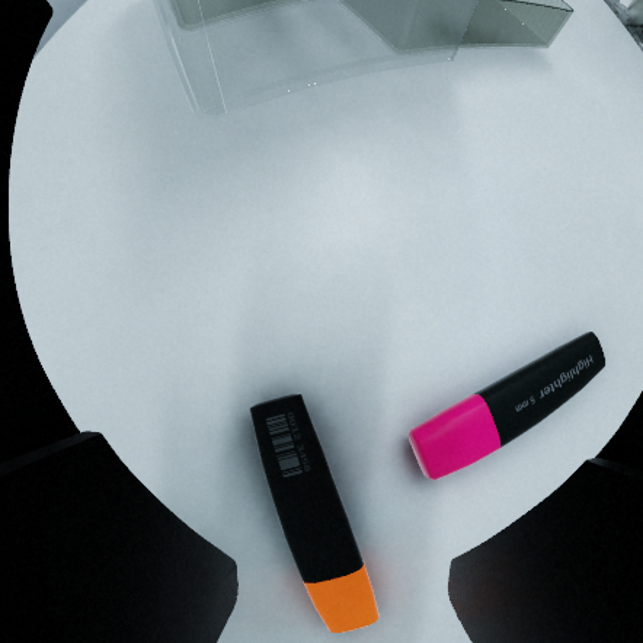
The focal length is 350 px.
Which is the more faraway one, the orange-capped black highlighter at (310,501) or point (578,51)? Return JSON. Answer: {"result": "point (578,51)"}
I want to know how far the pink-capped black highlighter at (556,368) is from the camera. Give it in cm. Return JSON. Answer: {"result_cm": 12.3}
what's the real distance point (578,51) to the pink-capped black highlighter at (556,368)
Give it in cm. Return JSON. Answer: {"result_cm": 32.8}
what is distance of point (230,502) to the camera
Give it in cm. Return JSON. Answer: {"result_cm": 12.5}
